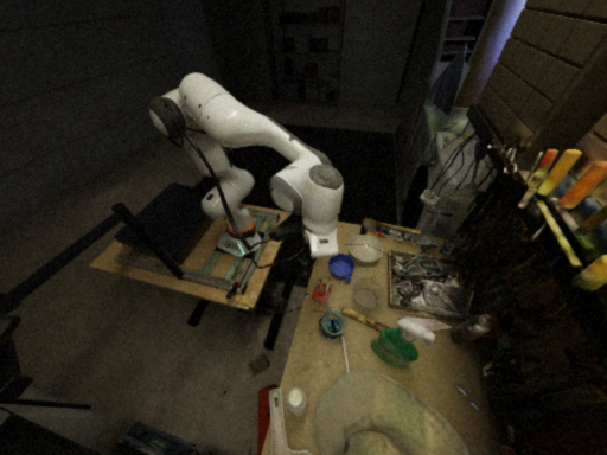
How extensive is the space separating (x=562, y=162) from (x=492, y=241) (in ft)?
1.908

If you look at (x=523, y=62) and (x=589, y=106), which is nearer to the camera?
(x=589, y=106)

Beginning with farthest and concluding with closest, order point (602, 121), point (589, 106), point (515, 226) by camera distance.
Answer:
point (515, 226)
point (589, 106)
point (602, 121)

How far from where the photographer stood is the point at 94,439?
123.7cm

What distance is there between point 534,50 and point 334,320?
32.04 inches

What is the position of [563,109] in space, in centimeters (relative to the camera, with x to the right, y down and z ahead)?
(40.9, -18.5, 33.9)

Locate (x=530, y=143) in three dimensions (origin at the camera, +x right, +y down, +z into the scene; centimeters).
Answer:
(40.5, -14.9, 38.5)

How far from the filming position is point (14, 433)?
852 millimetres

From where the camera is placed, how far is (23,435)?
0.846 metres

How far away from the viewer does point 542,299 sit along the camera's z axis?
535 mm

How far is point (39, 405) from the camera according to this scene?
3.607 ft

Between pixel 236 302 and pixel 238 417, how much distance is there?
88.8 centimetres

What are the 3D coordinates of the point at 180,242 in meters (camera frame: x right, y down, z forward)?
(-0.574, 0.069, 1.009)

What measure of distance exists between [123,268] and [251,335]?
3.139 feet

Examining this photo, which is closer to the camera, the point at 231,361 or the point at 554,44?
the point at 554,44

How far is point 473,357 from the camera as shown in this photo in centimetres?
68.0

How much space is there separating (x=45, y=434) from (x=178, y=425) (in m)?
0.631

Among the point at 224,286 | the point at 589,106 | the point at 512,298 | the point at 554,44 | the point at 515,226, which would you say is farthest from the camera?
the point at 224,286

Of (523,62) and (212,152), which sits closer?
(523,62)

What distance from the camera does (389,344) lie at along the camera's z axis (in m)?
0.599

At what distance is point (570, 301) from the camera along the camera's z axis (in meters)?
0.259

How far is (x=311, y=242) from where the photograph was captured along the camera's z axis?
50.0 centimetres

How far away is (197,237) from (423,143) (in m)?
2.021
